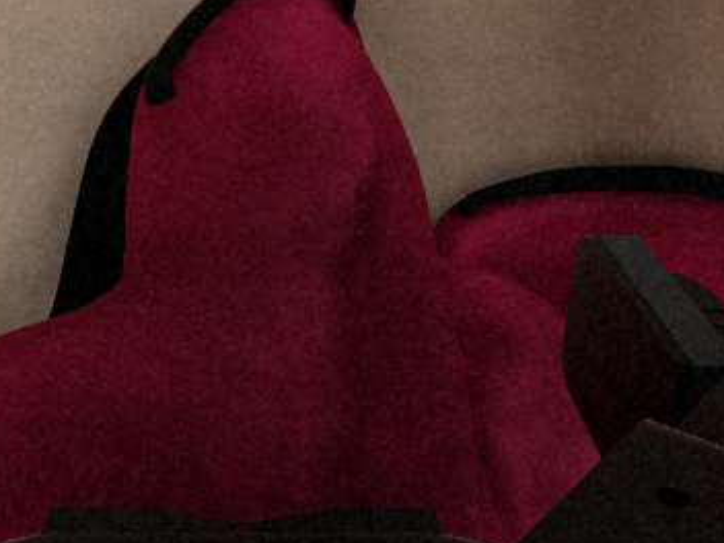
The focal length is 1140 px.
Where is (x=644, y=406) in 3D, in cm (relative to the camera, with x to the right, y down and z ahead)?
(3.0, 1.4, 12.5)

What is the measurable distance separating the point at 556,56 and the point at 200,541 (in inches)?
6.28

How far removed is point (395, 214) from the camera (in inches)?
5.46

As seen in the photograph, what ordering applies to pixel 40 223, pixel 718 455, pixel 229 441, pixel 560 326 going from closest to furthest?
1. pixel 718 455
2. pixel 229 441
3. pixel 560 326
4. pixel 40 223

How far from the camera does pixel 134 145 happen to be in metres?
0.169

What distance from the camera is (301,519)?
9.1 centimetres

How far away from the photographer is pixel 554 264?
0.707ft

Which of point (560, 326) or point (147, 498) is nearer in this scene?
point (147, 498)

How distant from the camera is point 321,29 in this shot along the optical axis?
0.512 ft

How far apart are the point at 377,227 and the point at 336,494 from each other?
0.032 metres

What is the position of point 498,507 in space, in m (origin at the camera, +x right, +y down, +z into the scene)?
(0.019, 0.033, 0.165)

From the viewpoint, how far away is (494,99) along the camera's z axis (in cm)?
22.3

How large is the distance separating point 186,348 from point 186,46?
67 millimetres

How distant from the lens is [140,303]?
0.141m

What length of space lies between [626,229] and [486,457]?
64 millimetres

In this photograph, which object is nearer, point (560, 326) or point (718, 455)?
point (718, 455)

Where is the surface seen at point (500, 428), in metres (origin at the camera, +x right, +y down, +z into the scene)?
(0.021, 0.023, 0.173)

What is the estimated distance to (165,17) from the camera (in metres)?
0.217

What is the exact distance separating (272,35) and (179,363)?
5.6 centimetres

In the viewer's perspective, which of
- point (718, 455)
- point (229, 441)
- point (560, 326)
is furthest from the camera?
point (560, 326)

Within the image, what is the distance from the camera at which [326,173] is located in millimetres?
120

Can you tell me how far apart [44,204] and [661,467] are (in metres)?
0.155

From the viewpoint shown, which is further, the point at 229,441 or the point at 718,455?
the point at 229,441
